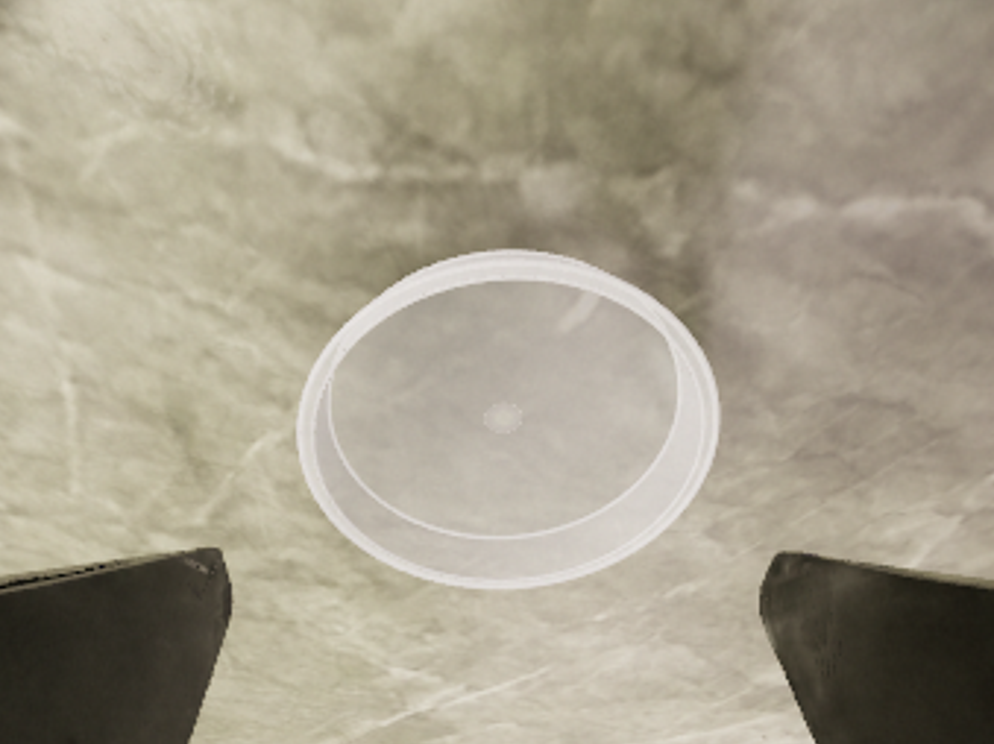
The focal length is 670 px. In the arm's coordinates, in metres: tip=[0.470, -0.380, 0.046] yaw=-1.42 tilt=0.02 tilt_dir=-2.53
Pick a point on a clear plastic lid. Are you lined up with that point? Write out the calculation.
Clear plastic lid: pixel (497, 373)
Spot straight below the gripper: (490, 424)
Gap right in the image ≈ 0.001 m
Gap up in the image ≈ 0.011 m
Image right, in the arm's axes = (cos(yaw), sin(yaw)) = (cos(-1.42), sin(-1.42)) = (0.150, -0.989)
Image up, in the arm's axes = (-sin(yaw), cos(yaw)) = (0.989, 0.150)
Move = gap right × image right + gap up × image up = 0.001 × (0.150, -0.989) + 0.011 × (0.989, 0.150) = (0.011, 0.001) m
Goal = tip + move = (0.470, -0.380) + (0.011, 0.001) = (0.481, -0.379) m
Length of the move = √(0.011² + 0.001²) = 0.011 m
Lined up (within 0.02 m)? 0.011 < 0.02, so yes
